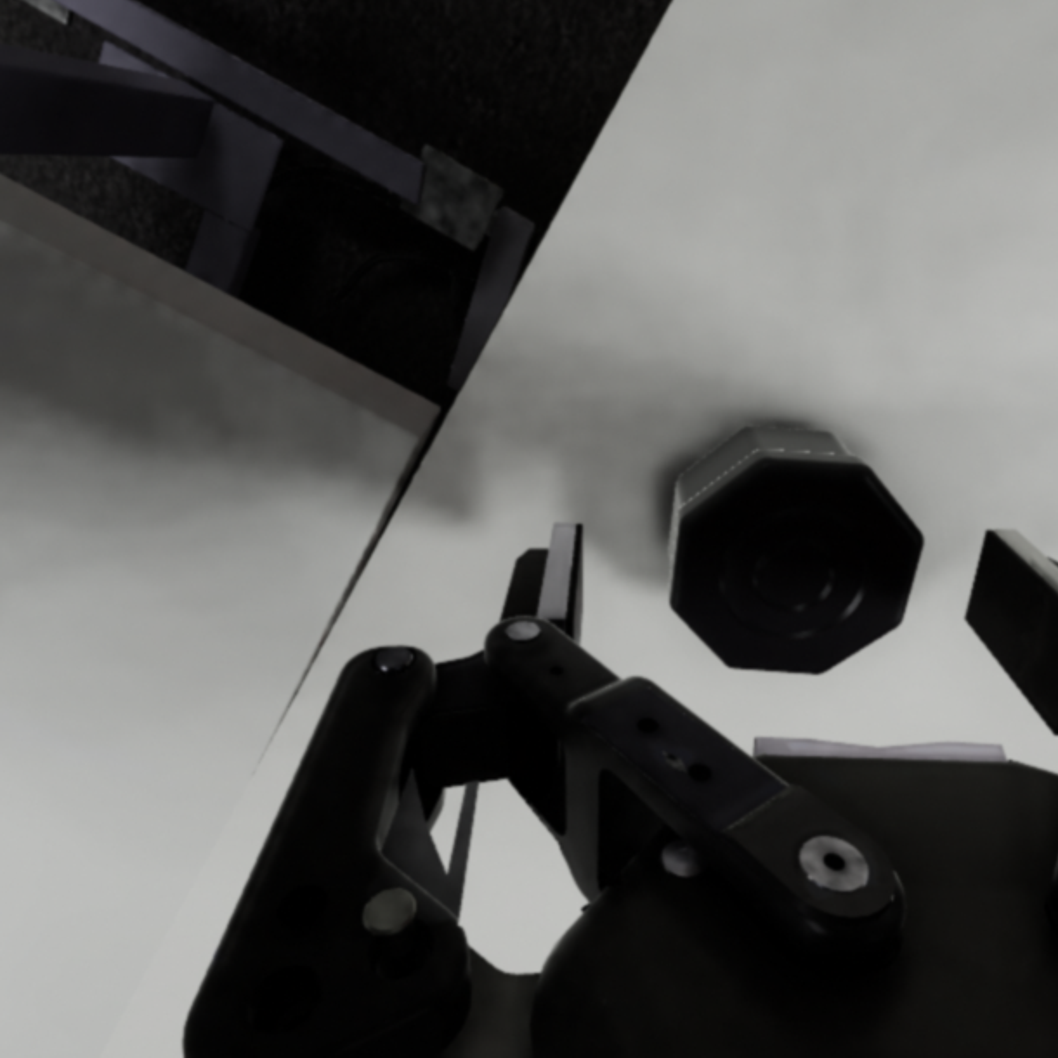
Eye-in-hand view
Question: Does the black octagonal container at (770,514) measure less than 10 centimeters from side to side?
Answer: Yes.

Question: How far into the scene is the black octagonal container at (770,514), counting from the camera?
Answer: Approx. 15.2 centimeters.

